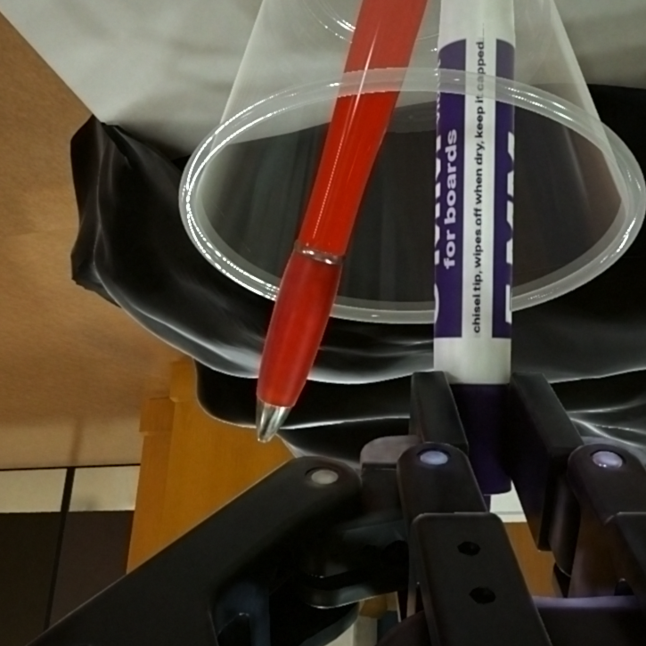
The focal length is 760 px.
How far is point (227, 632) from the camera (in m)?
0.106
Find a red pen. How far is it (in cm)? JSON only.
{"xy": [313, 311], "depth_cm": 18.7}
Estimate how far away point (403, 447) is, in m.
0.138
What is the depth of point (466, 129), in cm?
16.2
